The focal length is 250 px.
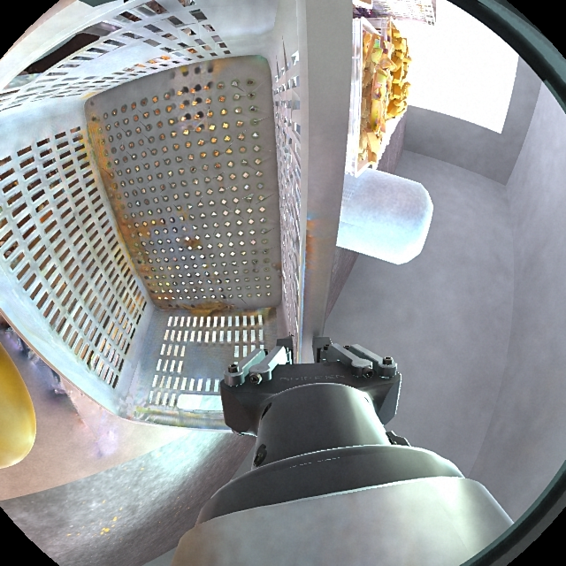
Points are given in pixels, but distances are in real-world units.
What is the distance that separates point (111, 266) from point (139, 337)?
16.8 cm

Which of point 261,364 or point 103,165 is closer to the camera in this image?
point 261,364

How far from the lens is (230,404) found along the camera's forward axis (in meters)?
0.106

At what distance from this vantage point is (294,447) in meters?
0.055

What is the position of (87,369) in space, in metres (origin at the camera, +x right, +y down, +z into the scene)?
(-0.309, 0.137, 0.292)

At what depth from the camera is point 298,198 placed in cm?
17.6

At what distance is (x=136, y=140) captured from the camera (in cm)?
29.8

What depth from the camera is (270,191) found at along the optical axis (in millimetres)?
387

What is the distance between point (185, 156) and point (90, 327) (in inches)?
12.32

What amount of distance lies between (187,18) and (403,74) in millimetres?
1213

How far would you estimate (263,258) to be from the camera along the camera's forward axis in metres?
0.474

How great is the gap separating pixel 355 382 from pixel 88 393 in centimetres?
40.1

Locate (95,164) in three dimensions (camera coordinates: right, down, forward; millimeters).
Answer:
(-322, -202, 306)

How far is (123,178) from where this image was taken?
337 mm

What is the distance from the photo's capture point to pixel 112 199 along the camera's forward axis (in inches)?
14.14

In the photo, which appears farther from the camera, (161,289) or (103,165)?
(161,289)

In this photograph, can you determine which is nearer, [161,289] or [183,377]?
[183,377]

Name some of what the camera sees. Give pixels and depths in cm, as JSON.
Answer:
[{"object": "pumpkin wedges", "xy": [380, 48], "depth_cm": 43.8}, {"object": "plastic basket", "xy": [309, 90], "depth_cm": 8.3}]
